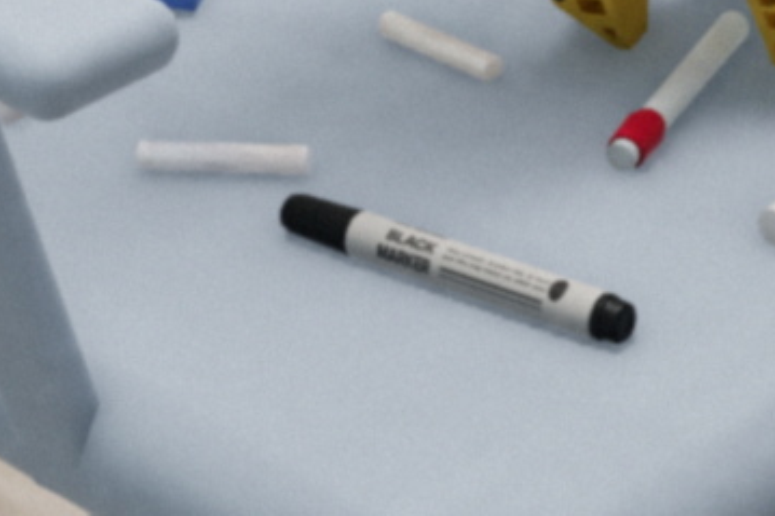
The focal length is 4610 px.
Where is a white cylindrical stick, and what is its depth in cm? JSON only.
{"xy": [219, 158], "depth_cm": 165.0}
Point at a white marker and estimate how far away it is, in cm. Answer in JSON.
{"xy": [417, 245], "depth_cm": 157.9}
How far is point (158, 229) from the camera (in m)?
1.622
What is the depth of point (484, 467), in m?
1.484
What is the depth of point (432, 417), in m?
1.510
